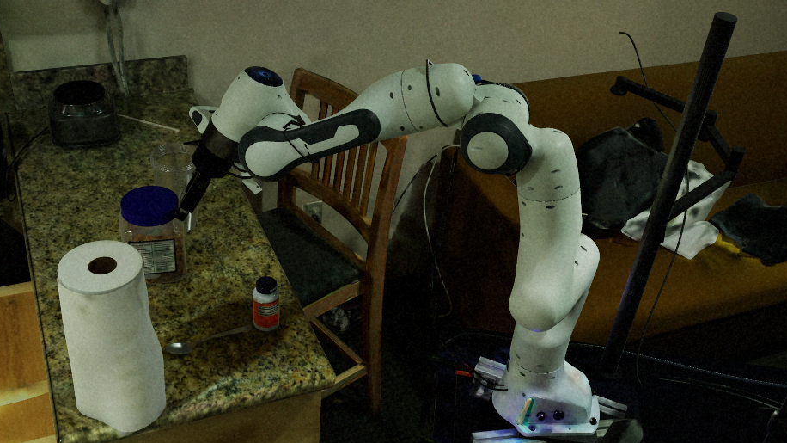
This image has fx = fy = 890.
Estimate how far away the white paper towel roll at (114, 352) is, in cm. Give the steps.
Actual size ≈ 33.1 cm
Edges: (96, 240), (128, 431)
Apparent size = sqrt((128 - 96)^2 + (431 - 240)^2) = 194 px
Depth = focal length * actual size / apparent size = 890 * 33.1 / 194 = 151.9 cm
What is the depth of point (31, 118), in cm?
233.2
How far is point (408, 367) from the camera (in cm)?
307.9
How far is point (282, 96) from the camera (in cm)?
159.8
